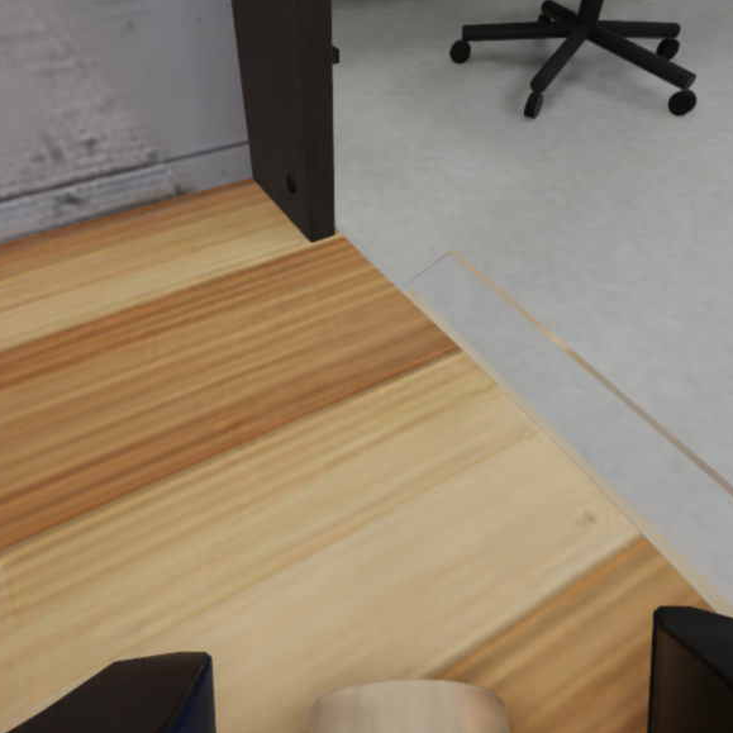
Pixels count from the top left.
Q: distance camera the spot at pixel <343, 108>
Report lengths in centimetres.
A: Roughly 148.7 cm.
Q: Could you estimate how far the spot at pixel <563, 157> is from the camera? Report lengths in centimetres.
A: Roughly 133.9 cm.
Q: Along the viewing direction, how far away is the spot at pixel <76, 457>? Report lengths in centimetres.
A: Roughly 13.4 cm.
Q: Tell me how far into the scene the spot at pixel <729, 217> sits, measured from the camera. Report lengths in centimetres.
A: Roughly 119.0 cm.
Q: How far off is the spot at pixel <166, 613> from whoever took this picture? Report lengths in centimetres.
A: Roughly 11.2 cm.
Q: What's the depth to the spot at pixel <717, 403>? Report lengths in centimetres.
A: Roughly 86.3 cm.
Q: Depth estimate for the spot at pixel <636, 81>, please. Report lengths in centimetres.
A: Roughly 163.1 cm.
